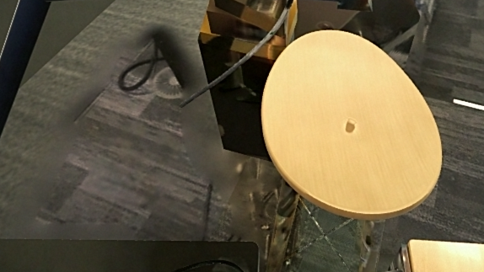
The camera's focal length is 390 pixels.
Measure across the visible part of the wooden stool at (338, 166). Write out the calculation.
Real size ≈ 26.5 cm
Edge pixels: (274, 166), (440, 166)
Size in pixels = 440 - 274 = 166 px
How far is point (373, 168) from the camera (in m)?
0.619
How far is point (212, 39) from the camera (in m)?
1.067
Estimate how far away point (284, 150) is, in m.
0.663
